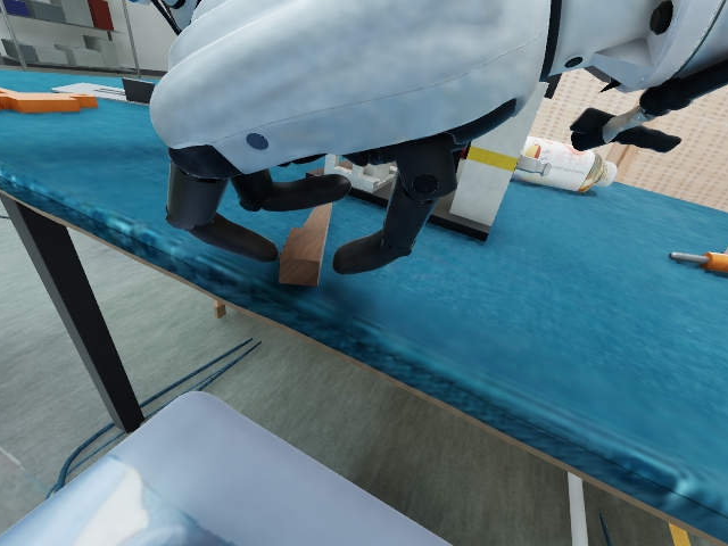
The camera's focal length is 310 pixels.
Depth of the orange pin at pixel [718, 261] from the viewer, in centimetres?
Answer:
Depth: 27.1 cm.
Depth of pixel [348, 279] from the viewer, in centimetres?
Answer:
Depth: 18.4 cm.
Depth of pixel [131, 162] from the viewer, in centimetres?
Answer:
Depth: 28.0 cm.
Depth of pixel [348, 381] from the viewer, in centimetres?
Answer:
Depth: 95.6 cm.
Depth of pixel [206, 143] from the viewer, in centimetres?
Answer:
Depth: 8.9 cm.
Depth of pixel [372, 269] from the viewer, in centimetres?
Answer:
Depth: 15.6 cm.
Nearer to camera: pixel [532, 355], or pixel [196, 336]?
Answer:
I'd say pixel [532, 355].
